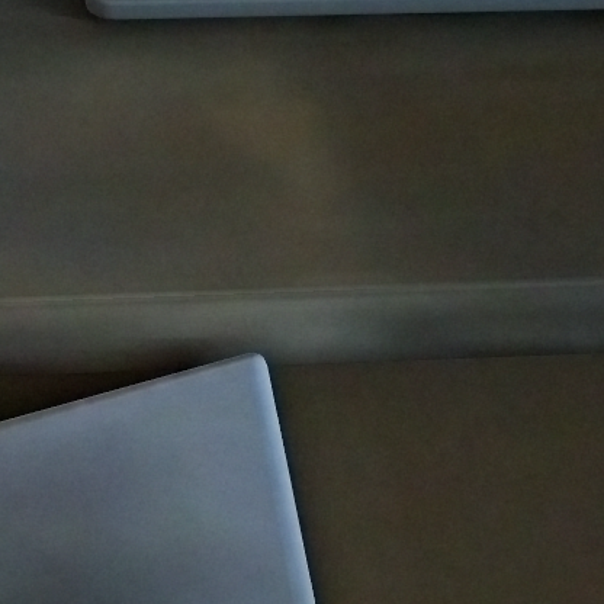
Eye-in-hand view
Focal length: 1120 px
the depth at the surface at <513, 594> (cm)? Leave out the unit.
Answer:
13.9
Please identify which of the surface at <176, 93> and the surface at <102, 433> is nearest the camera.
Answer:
surface at <102, 433>
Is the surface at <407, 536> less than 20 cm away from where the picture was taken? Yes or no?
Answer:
yes
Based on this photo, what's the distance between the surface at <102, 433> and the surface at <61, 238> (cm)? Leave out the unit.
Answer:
2.8
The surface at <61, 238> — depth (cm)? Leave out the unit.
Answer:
14.9
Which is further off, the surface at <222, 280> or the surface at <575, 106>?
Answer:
surface at <575, 106>
